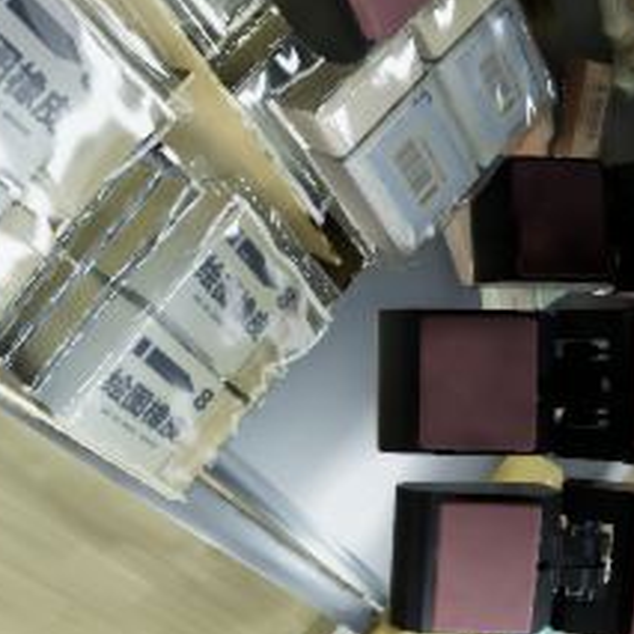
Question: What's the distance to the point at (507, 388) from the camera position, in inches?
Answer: 5.0 in.

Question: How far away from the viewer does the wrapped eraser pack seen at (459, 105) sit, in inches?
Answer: 5.1 in.

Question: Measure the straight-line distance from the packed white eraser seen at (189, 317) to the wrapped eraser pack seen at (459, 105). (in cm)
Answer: 6.1 cm.

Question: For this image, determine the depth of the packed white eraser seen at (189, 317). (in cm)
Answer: 12.9 cm.

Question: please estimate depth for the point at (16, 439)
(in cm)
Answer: 121.9 cm.

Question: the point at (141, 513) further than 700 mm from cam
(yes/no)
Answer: Yes.

